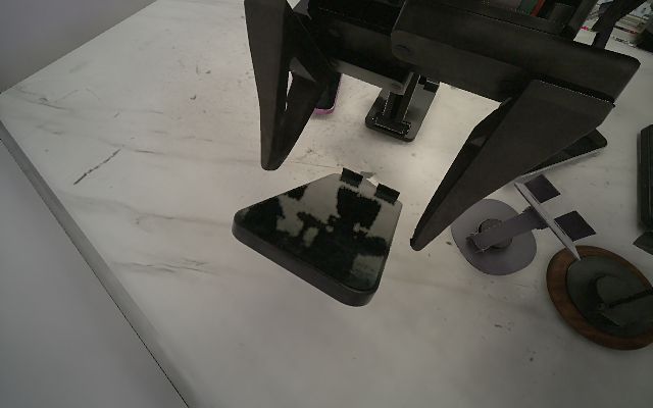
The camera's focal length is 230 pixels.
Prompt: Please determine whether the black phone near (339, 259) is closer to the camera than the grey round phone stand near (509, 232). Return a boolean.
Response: True

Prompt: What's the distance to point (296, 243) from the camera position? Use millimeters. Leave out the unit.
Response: 98

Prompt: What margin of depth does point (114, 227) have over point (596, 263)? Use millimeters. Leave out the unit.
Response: 54

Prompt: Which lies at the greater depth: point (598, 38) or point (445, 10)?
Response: point (598, 38)

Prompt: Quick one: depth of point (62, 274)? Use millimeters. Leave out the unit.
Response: 237

